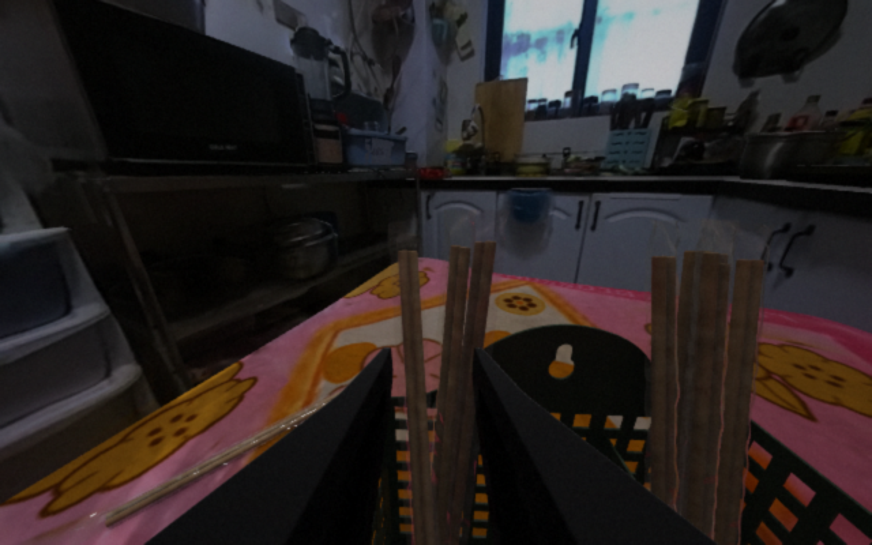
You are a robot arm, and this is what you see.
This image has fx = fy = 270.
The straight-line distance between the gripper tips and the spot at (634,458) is 0.133m.
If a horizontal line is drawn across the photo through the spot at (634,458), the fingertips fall above it.
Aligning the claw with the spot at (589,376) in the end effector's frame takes 0.076m right and 0.026m down.
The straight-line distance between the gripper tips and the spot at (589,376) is 0.081m.
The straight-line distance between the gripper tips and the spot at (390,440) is 0.076m.
